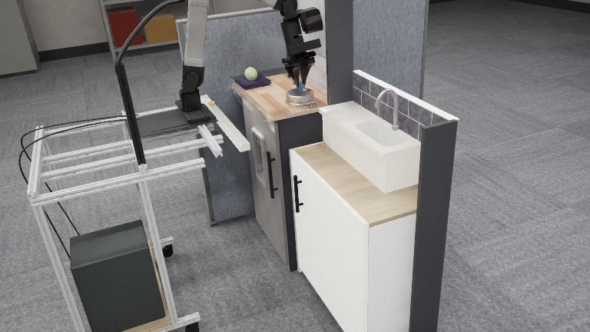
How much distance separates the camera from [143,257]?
1360 mm

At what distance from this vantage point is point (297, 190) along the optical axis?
1504 millimetres

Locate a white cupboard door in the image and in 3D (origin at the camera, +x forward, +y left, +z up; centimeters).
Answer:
(318,237), at (147.8, -7.0, -21.4)

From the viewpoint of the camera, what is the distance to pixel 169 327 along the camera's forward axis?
1.46m

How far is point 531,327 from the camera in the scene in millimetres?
1469

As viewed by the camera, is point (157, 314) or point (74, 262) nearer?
point (74, 262)

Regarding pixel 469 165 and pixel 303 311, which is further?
pixel 469 165

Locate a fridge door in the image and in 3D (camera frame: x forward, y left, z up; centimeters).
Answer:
(263, 137), at (163.3, 10.3, 9.6)

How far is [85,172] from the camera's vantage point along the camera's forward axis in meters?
1.30

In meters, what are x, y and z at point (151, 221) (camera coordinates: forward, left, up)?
(1.305, 0.381, -0.148)

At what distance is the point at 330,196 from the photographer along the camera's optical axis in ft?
4.30

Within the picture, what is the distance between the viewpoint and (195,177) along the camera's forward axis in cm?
244.1

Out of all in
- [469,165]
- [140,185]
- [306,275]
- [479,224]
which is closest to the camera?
[140,185]

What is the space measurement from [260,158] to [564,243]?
3.815 ft

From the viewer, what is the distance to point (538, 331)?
145.5 centimetres

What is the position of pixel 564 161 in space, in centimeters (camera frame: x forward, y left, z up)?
(235.9, -129.3, 2.0)

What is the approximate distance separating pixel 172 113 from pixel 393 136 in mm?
690

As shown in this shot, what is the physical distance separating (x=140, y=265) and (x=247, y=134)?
0.66m

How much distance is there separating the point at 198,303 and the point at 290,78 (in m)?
0.86
